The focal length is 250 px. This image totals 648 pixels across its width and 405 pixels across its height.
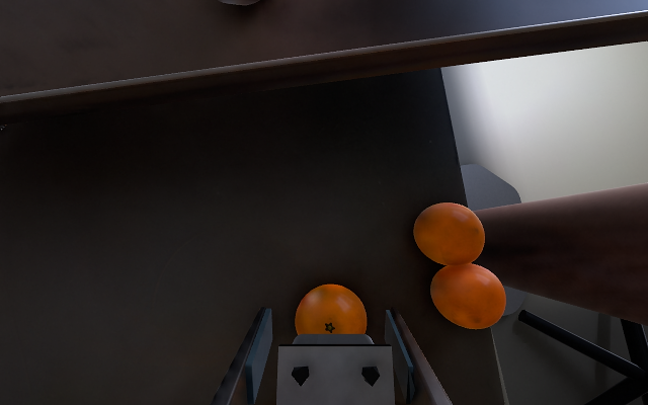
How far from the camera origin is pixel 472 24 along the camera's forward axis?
3.08 inches

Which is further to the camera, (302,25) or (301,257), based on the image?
(301,257)

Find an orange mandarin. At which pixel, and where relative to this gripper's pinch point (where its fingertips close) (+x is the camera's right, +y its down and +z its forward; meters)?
(472, 288), offset (0.087, -0.023, -0.003)

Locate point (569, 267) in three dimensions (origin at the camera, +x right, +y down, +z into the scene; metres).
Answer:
(0.326, 0.087, 0.333)

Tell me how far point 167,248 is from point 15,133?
0.160 metres

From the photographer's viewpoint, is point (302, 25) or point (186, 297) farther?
point (186, 297)

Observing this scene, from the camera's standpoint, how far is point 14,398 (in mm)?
179

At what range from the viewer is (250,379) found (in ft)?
0.371

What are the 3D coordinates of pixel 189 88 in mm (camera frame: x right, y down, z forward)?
(-44, -38, 83)

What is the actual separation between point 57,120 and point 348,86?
0.241 m

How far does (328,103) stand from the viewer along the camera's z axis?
0.207 m

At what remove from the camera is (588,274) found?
0.310 metres

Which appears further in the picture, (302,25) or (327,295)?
(327,295)

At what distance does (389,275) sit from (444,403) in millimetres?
98

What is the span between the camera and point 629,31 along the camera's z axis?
8.6 centimetres

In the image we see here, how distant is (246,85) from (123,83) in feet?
0.118

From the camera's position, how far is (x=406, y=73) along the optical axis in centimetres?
21.0

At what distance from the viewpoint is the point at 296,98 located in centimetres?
20.8
